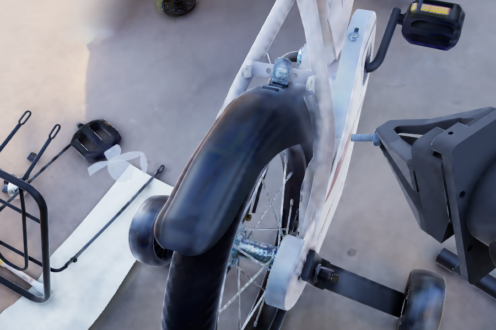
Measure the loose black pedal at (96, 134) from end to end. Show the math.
Physical size: about 7.5 cm
Opposite edges: (78, 153), (108, 123)
Size in pixels = sqrt((108 - 78)^2 + (153 - 123)^2) = 42 px
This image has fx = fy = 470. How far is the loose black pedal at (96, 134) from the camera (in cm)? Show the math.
Depth = focal length * physical size / size in pixels = 470 * 7.5 / 42 = 83.9 cm
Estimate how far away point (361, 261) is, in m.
0.685
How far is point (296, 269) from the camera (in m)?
0.475
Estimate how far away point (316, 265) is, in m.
0.516
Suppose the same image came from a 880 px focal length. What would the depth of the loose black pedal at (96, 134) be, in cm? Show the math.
Depth = focal length * physical size / size in pixels = 880 * 7.5 / 42 = 157.1 cm
